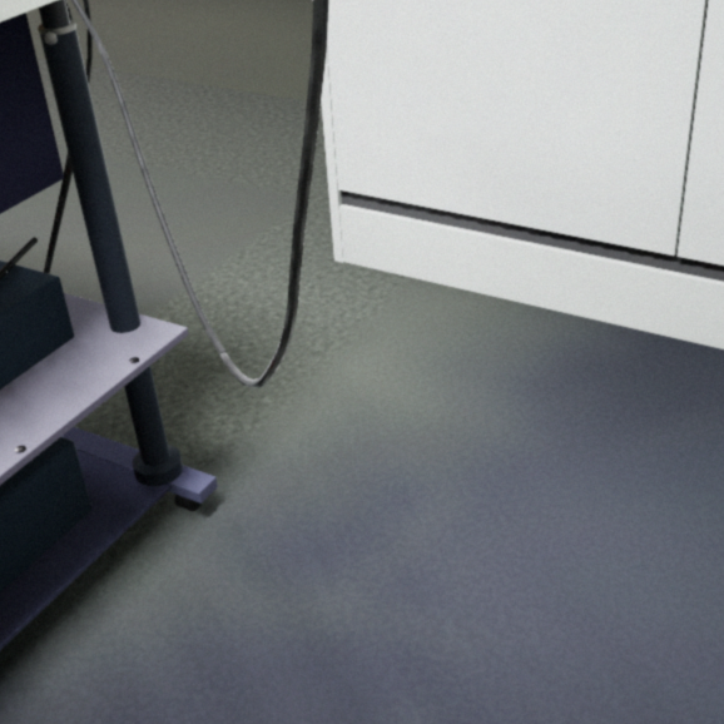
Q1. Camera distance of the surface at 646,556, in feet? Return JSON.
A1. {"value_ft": 4.5}

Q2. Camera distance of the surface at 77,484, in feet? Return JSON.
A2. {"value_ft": 4.6}

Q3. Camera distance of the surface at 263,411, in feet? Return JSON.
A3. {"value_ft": 5.6}

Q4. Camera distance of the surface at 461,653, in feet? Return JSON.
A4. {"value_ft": 4.2}

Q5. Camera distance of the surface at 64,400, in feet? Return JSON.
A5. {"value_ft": 4.0}

